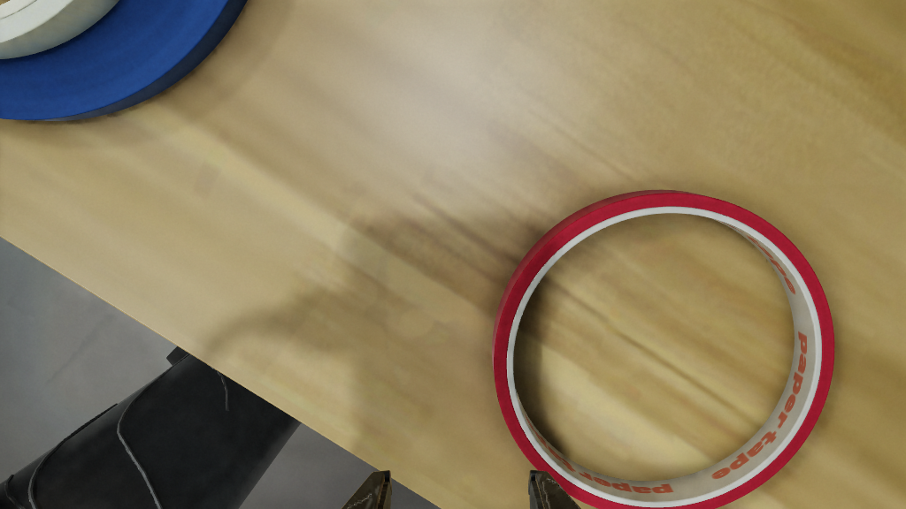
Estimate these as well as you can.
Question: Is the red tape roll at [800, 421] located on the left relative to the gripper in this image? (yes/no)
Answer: no

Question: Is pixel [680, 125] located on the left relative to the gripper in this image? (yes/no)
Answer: no

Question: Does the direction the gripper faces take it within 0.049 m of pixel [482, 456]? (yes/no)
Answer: yes

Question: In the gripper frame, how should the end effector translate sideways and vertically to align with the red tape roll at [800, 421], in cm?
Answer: right 8.7 cm, then down 1.9 cm

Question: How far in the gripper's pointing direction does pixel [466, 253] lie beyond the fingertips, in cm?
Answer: 6.1 cm

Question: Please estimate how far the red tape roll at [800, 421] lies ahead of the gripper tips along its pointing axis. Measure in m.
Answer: 0.034 m

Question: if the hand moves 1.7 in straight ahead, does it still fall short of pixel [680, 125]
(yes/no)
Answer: yes

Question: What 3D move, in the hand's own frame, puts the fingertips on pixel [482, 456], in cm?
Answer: right 0.7 cm, then down 3.8 cm, then forward 4.0 cm

